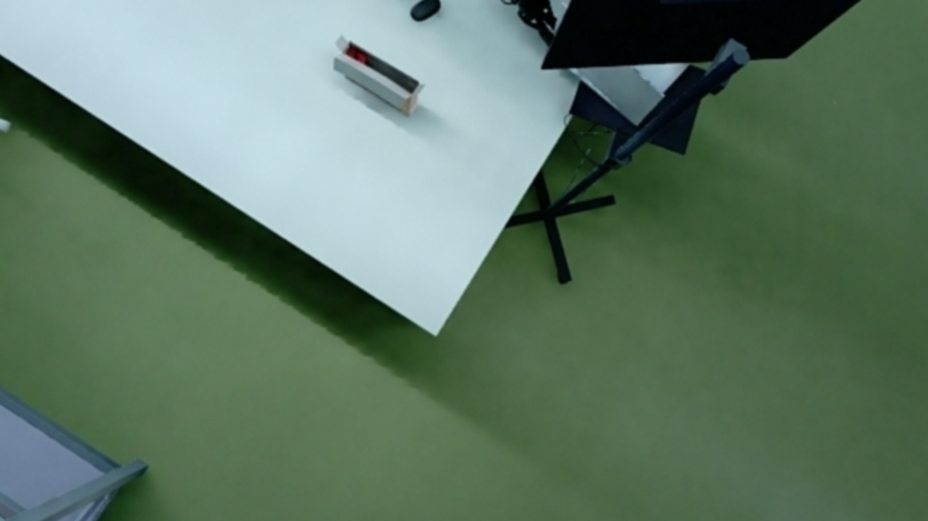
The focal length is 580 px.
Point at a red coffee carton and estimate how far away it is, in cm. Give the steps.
Position in the image: (384, 81)
Edge pixels: (338, 54), (416, 101)
Size in the image = sqrt((416 - 338)^2 + (101 - 54)^2) = 91 px
Real size ≈ 26.2 cm
Depth = focal length * real size / size in the image = 580 * 26.2 / 91 = 167.0 cm
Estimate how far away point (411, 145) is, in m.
1.81
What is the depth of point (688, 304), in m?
2.52
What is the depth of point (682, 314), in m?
2.51
